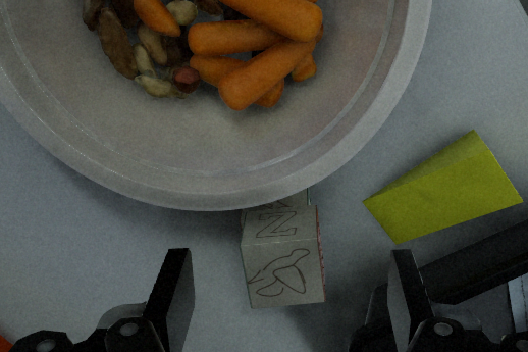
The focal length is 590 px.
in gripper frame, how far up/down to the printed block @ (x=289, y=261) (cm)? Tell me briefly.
The gripper should go 1.6 cm down.
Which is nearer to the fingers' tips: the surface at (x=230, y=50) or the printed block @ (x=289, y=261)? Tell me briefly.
Nearer: the printed block @ (x=289, y=261)
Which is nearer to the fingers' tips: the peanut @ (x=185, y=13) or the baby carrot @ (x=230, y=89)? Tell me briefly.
Nearer: the baby carrot
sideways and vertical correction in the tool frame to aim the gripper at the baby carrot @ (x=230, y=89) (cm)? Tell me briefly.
It's 2.3 cm to the left and 4.4 cm up.
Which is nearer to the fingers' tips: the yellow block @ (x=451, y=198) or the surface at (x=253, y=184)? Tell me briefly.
Nearer: the surface at (x=253, y=184)
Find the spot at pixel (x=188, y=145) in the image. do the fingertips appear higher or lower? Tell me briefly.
In the image, the fingertips appear lower than the spot at pixel (x=188, y=145).
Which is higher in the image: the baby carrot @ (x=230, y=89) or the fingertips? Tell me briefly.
In the image, the baby carrot @ (x=230, y=89) appears higher than the fingertips.
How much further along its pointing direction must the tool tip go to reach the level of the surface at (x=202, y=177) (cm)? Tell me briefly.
About 4.0 cm along the axis.
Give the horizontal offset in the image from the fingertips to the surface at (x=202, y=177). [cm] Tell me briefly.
3.4 cm to the left, approximately.
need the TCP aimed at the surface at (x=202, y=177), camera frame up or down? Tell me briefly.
Shift up, then it points at the surface at (x=202, y=177).
